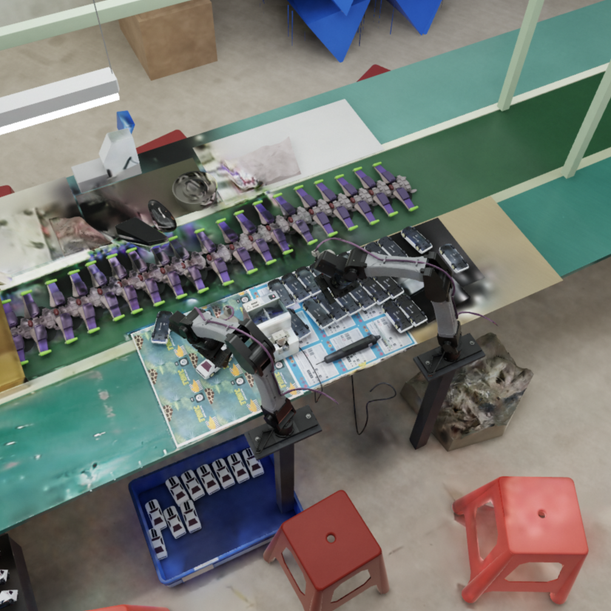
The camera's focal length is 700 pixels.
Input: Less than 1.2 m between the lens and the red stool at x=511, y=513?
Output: nope
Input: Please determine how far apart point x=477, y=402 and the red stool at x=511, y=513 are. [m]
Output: A string stretched from point x=477, y=402 to the red stool at x=511, y=513 would measure 0.65 m.
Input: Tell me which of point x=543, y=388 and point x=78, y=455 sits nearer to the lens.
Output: Out of point x=543, y=388 and point x=78, y=455, closest to the camera is point x=78, y=455.
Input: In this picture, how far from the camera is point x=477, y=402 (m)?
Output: The camera is separated from point x=477, y=402 by 2.92 m.
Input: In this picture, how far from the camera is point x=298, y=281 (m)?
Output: Judging by eye, point x=298, y=281 is 2.49 m from the camera.
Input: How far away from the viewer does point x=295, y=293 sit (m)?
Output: The picture puts point x=295, y=293 at a depth of 2.46 m.
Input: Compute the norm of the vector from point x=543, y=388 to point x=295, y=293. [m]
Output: The 3D distance between point x=543, y=388 and point x=295, y=293 comes to 1.34 m.
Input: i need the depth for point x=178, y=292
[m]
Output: From the viewpoint of this photo, point x=178, y=292 is 2.47 m away.
